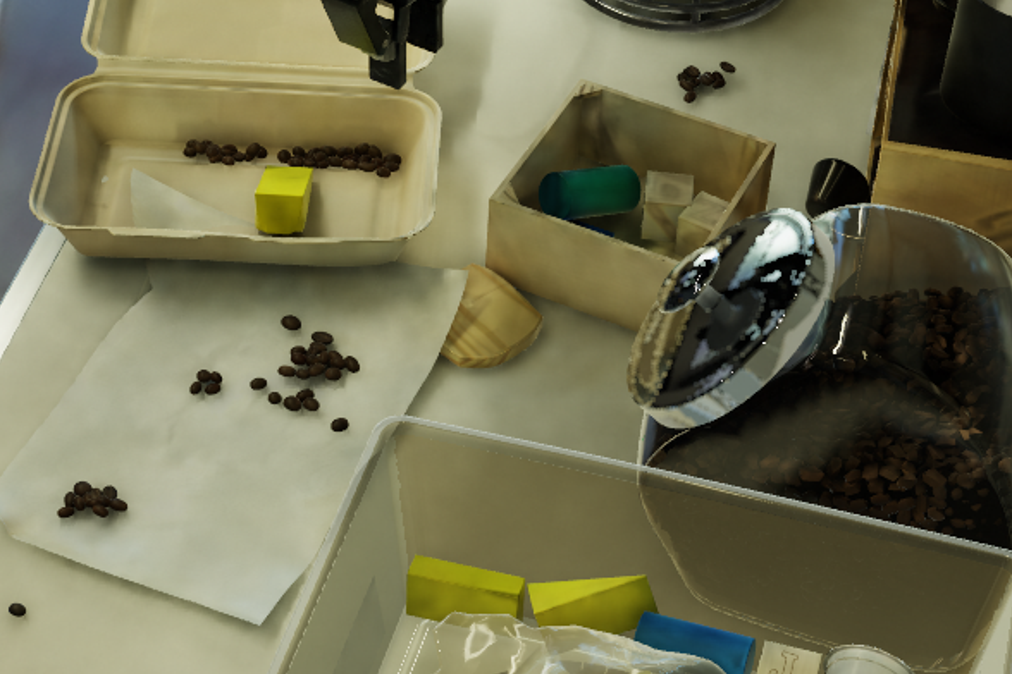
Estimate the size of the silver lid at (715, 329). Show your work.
Actual size ≈ 12.5 cm
Edge pixels: (640, 405), (817, 228)
Apparent size = sqrt((817 - 640)^2 + (405 - 228)^2) = 250 px
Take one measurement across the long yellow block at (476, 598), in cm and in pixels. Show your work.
Actual size ≈ 6.1 cm
Edge pixels: (406, 583), (523, 608)
Apparent size = sqrt((523 - 406)^2 + (608 - 583)^2) = 120 px
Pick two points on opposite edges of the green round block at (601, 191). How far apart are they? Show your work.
Actual size ≈ 6.4 cm
Edge pixels: (538, 198), (640, 187)
Apparent size = sqrt((640 - 538)^2 + (198 - 187)^2) = 103 px
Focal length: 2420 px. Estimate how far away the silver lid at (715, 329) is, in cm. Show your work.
Depth = focal length * actual size / apparent size = 2420 * 12.5 / 250 = 121.0 cm
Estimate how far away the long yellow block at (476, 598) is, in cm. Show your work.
Depth = focal length * actual size / apparent size = 2420 * 6.1 / 120 = 123.0 cm
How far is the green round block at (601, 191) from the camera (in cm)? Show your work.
Depth = focal length * actual size / apparent size = 2420 * 6.4 / 103 = 150.4 cm
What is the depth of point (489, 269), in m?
1.448
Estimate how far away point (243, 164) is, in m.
1.520
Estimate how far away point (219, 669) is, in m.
1.223
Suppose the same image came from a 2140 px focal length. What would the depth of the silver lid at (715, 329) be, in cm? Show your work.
Depth = focal length * actual size / apparent size = 2140 * 12.5 / 250 = 107.0 cm
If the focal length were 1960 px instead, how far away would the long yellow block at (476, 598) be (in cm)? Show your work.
Depth = focal length * actual size / apparent size = 1960 * 6.1 / 120 = 99.6 cm
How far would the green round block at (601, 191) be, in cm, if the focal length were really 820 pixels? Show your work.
Depth = focal length * actual size / apparent size = 820 * 6.4 / 103 = 51.0 cm
